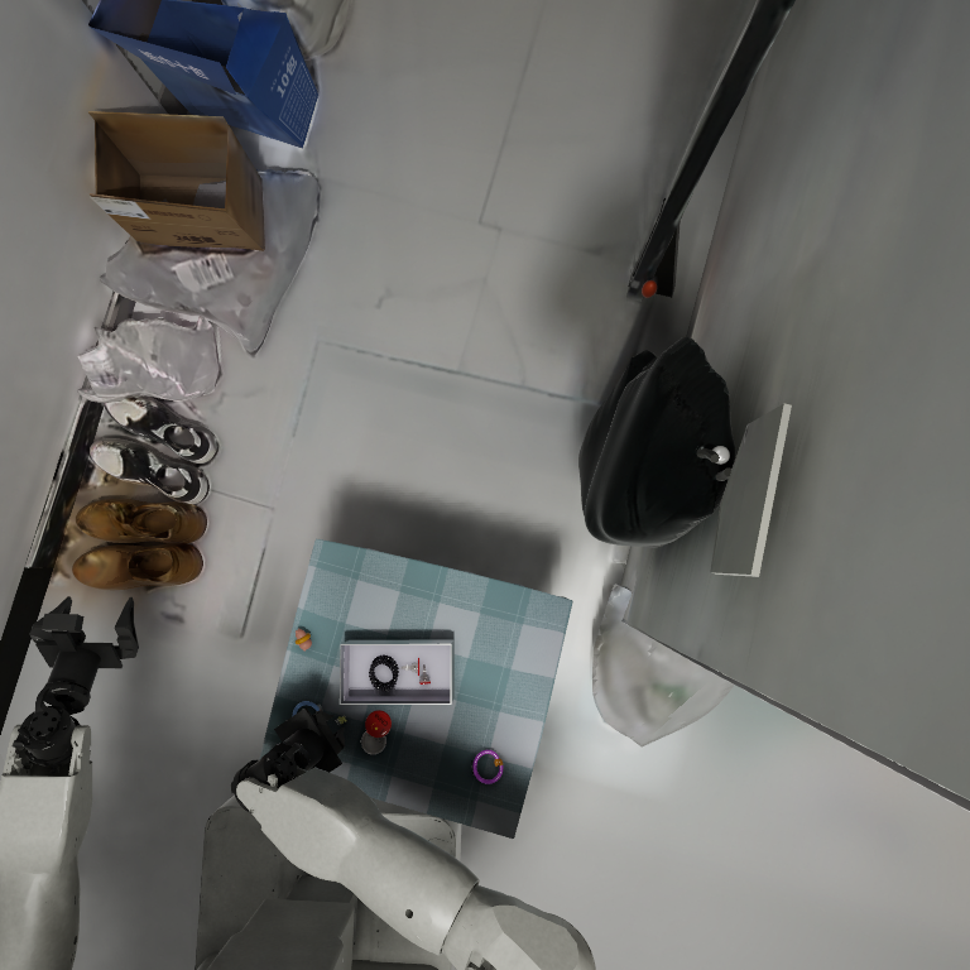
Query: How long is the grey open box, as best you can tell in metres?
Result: Around 0.19 metres long.
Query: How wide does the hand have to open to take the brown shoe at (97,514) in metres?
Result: About 0.10 metres across.
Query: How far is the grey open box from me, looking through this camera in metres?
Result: It's roughly 1.27 metres from the lens.
